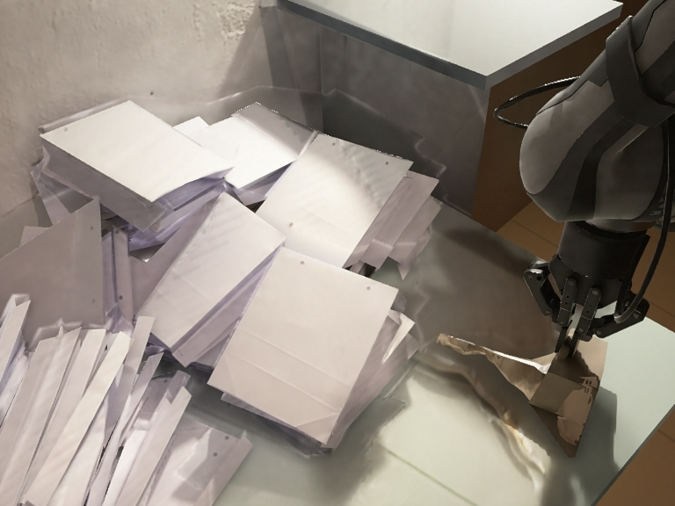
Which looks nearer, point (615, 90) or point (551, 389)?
point (615, 90)

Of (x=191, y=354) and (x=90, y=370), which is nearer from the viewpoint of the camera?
(x=90, y=370)

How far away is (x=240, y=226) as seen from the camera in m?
0.838

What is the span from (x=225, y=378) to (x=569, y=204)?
1.343 ft

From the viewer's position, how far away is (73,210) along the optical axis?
0.867 metres

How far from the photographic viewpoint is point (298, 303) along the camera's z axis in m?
0.776

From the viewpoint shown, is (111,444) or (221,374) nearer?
(111,444)

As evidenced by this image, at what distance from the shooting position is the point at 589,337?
2.503ft

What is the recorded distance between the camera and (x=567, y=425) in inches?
30.16

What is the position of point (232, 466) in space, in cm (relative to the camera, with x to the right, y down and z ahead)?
(-11.2, 22.8, 74.6)

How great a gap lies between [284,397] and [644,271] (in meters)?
1.576

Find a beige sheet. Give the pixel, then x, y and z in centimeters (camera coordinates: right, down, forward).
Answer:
(557, 379), at (24.0, 13.8, 76.3)

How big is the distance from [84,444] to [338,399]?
0.252m

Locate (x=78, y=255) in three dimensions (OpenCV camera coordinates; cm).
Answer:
(-28.3, 0.2, 76.7)

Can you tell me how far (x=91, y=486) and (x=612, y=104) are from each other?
0.557 metres

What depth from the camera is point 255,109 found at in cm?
99.5

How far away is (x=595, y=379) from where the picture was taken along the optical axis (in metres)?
0.762

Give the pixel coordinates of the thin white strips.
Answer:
(113, 492)

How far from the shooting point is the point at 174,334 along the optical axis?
777 mm
